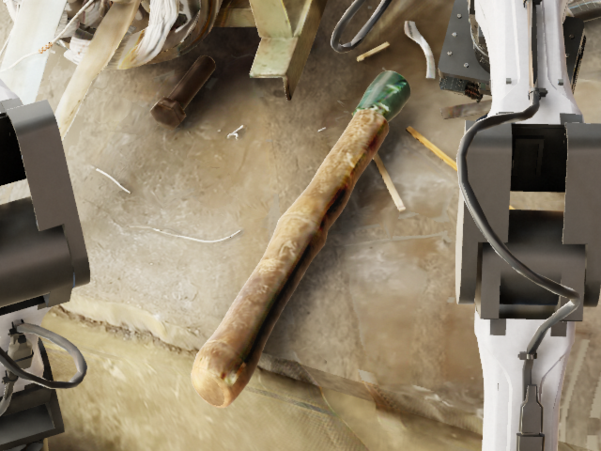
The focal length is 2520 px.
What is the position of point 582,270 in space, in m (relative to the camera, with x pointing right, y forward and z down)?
(0.180, 1.606, 0.028)

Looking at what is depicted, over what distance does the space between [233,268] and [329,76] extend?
235 millimetres

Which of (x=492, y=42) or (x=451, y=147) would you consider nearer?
(x=492, y=42)

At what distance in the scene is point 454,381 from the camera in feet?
6.48

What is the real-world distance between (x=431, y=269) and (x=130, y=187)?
0.26 m

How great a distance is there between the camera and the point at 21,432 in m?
1.83

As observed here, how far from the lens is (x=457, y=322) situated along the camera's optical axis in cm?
201.1

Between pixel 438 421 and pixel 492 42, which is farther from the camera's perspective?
pixel 438 421

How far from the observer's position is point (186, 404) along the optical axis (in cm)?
206.6

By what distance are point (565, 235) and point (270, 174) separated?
1.815ft

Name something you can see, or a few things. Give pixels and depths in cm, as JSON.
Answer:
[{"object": "pale stick", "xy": [400, 204], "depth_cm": 209.2}, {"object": "curved grey strip", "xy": [408, 29], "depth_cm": 222.5}, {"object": "wooden club", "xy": [238, 330], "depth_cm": 195.8}, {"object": "long flat strip", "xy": [83, 79], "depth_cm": 209.0}]

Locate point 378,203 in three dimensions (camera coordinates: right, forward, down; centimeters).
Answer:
(6.5, 209.5, -1.8)

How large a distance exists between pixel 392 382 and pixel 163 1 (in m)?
0.38

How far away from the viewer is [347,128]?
2.11m

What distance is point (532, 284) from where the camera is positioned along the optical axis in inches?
63.39

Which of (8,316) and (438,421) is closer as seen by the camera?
(8,316)

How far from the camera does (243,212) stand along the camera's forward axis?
208.4cm

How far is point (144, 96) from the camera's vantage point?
216.8 centimetres
